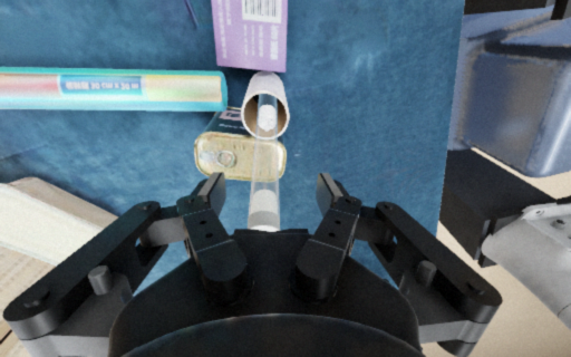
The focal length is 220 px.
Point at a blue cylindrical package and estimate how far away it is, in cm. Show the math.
Pixel: (55, 90)
Edge pixels: (113, 69), (113, 110)
Apparent size = 110 - 69 = 41 px
True size ≈ 4.4 cm
Depth = focal length · true size / apparent size = 220 · 4.4 / 41 = 23.6 cm
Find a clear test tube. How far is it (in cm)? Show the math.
Pixel: (265, 163)
Edge pixels: (253, 155), (277, 155)
Apparent size = 277 - 253 = 24 px
True size ≈ 1.9 cm
Depth = focal length · true size / apparent size = 220 · 1.9 / 24 = 17.4 cm
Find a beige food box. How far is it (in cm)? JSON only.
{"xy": [104, 216], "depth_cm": 36.6}
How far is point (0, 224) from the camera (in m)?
0.323
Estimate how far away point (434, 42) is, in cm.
26.2
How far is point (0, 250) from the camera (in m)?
0.597
